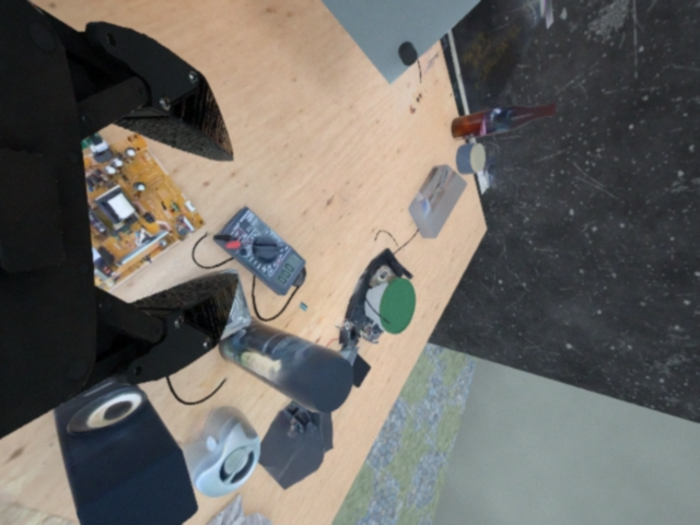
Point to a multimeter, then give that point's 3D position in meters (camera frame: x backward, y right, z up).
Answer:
[284, 267], at (-0.475, -0.095, -0.007)

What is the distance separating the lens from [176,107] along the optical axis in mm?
127

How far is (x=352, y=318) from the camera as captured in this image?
25.34 inches

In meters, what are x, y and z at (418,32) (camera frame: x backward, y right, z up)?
(-0.440, 0.092, 0.311)

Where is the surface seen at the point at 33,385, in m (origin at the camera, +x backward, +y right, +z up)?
(-0.062, -0.060, -0.023)

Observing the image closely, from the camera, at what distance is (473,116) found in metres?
0.829

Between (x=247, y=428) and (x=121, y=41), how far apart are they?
45.9cm

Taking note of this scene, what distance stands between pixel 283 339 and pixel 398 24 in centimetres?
43.1

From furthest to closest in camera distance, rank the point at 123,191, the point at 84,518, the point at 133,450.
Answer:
the point at 123,191, the point at 133,450, the point at 84,518

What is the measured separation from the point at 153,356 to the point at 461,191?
2.855 ft

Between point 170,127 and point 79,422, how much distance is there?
31.6 centimetres

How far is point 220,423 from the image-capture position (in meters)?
0.436

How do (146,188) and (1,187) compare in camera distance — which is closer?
(1,187)

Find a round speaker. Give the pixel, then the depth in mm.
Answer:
(211, 451), 408 mm

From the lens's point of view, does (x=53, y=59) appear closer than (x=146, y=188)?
Yes

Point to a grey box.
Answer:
[439,194]

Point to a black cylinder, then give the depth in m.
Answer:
(313, 364), 0.340 m

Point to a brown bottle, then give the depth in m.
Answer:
(473,124), 0.827 m

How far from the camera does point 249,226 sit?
1.477 ft

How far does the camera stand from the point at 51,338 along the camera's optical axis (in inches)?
2.57

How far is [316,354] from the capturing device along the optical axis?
0.349 metres

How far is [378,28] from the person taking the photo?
16.73 inches
